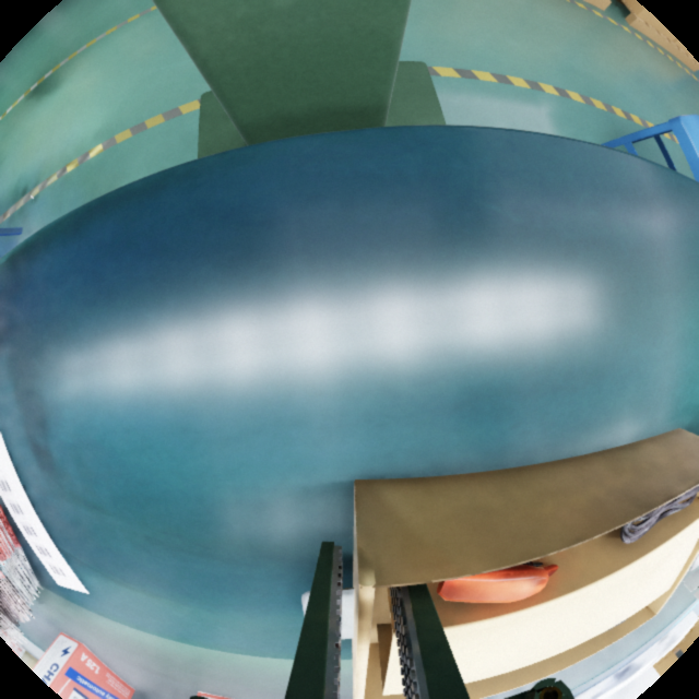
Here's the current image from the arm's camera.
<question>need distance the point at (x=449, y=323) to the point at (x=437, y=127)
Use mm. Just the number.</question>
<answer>96</answer>
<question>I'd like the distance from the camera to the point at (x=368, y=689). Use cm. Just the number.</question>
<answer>11.4</answer>
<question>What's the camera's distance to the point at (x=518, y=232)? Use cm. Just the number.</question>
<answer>12.5</answer>
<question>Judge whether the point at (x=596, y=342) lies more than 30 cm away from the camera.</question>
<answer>No.</answer>
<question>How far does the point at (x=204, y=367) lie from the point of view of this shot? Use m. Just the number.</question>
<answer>0.133</answer>
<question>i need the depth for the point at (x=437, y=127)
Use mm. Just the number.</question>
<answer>119</answer>
